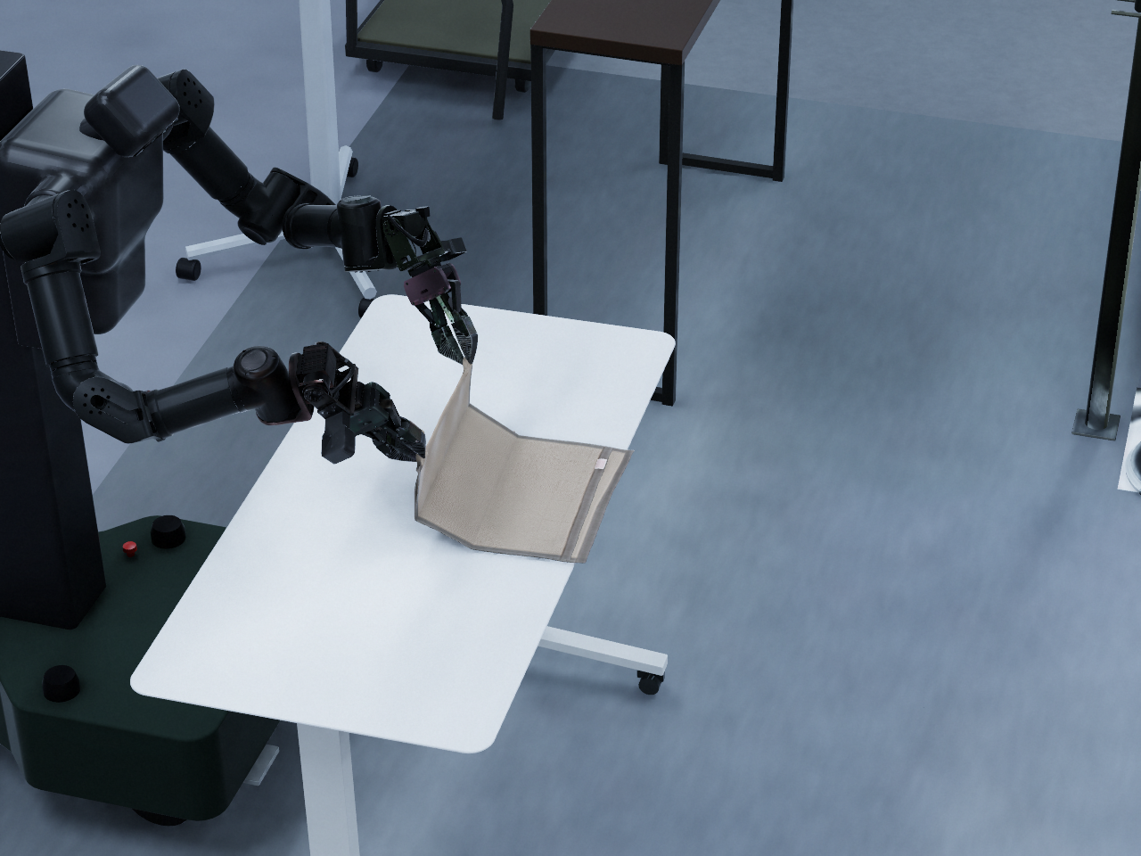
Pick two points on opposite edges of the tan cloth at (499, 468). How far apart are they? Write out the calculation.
True span: about 32.0 cm
Endpoints: (431, 435), (602, 518)
Span in pixels = sqrt((602 - 431)^2 + (518 - 435)^2) = 190 px
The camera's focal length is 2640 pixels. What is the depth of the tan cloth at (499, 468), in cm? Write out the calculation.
Distance = focal length * true span / span in pixels = 2640 * 32.0 / 190 = 444.6 cm
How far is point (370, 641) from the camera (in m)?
4.19
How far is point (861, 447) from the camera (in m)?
5.99
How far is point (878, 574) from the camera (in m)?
5.61
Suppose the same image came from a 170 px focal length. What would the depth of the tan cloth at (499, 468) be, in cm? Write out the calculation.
Distance = focal length * true span / span in pixels = 170 * 32.0 / 190 = 28.6 cm
